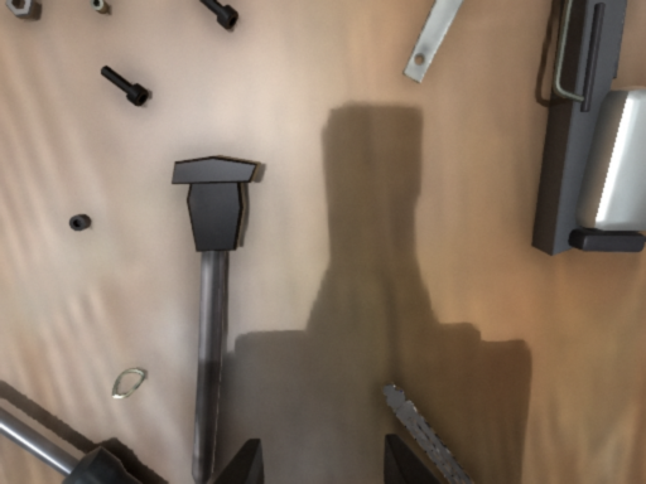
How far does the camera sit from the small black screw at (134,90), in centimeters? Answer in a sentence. Looking through the camera, the small black screw at (134,90) is about 11.2 centimeters away.
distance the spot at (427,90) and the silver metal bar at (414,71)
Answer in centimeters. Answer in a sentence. The straight-line distance between the spot at (427,90) and the silver metal bar at (414,71) is 0.7 centimeters.
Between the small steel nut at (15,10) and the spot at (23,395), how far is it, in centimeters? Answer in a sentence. The real-world distance between the spot at (23,395) and the small steel nut at (15,10) is approximately 11.2 centimeters.
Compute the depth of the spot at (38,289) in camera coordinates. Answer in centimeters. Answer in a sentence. From where the picture was taken, the spot at (38,289) is about 12.8 centimeters away.
